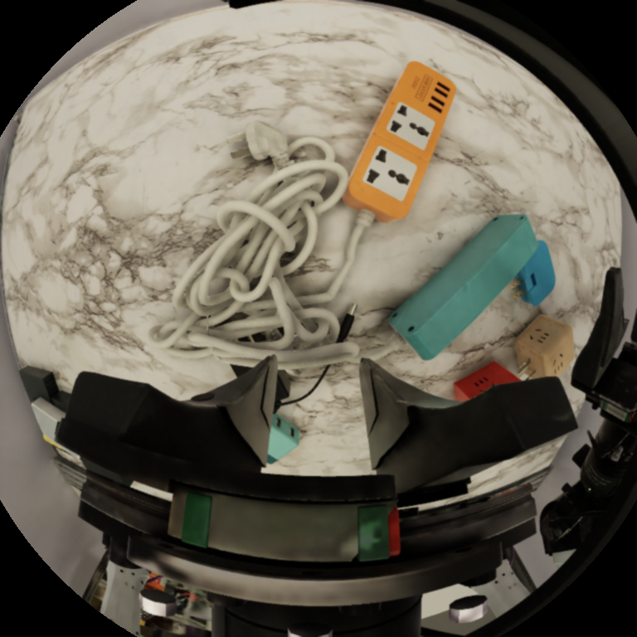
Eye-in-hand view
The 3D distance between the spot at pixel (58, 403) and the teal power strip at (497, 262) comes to 54.1 centimeters.
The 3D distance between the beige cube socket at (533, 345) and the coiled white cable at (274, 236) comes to 27.8 centimeters.
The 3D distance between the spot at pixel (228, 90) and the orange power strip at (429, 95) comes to 17.8 centimeters.
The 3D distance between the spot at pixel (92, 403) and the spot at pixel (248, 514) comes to 3.3 centimeters.
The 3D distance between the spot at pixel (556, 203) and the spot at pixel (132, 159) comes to 48.4 centimeters.
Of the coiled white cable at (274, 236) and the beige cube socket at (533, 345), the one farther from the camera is the beige cube socket.
